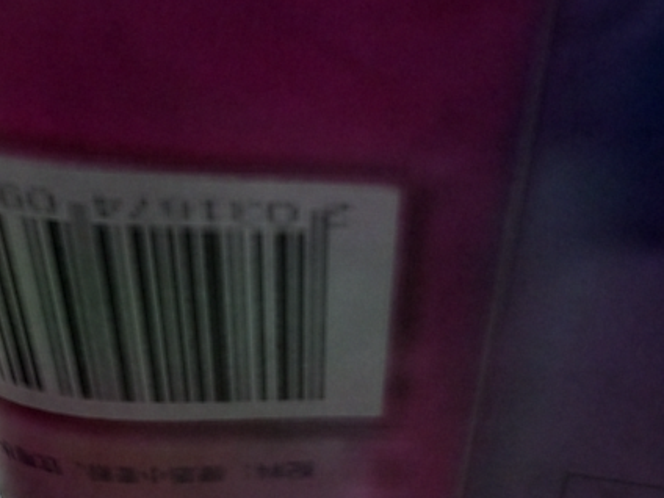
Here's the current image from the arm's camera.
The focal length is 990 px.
[request] Find the distance between point (631, 30) and the camera. Measure in inches.
[reply] The photo places point (631, 30) at a depth of 2.2 in.
[request] How much is the distance from point (273, 184) to point (661, 439) (inches)?
[reply] Measured point to point, point (273, 184) and point (661, 439) are 1.5 in apart.
[request] Give the depth of point (528, 379) relative to the camera. Measure in inches.
[reply] Along the camera's viewing axis, point (528, 379) is 3.0 in out.
